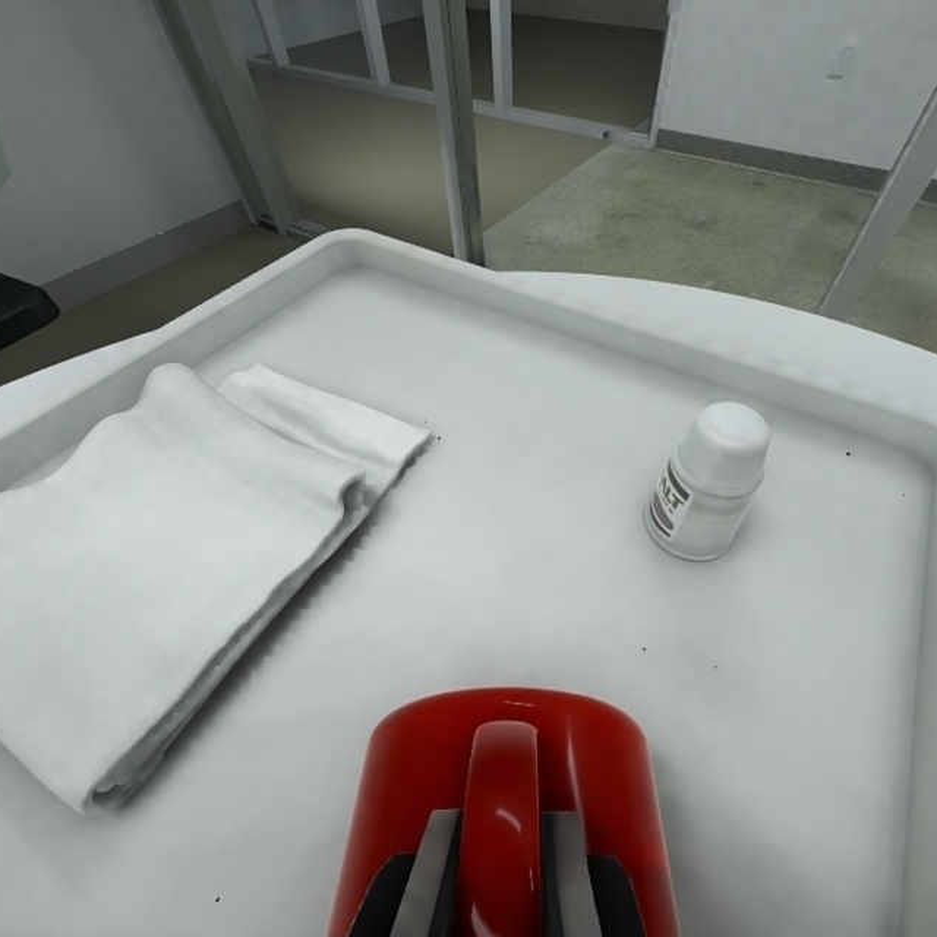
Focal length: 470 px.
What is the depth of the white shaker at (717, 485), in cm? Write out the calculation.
Actual span ~ 3.7 cm
Endpoints: (667, 460), (750, 501)
Span in the image = sqrt((750 - 667)**2 + (501 - 460)**2) = 93 px
Distance from the camera = focal length * actual span / span in the image = 470 * 3.7 / 93 = 18.7 cm
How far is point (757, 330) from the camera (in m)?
0.343
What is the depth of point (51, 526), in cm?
20.1
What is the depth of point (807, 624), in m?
0.203
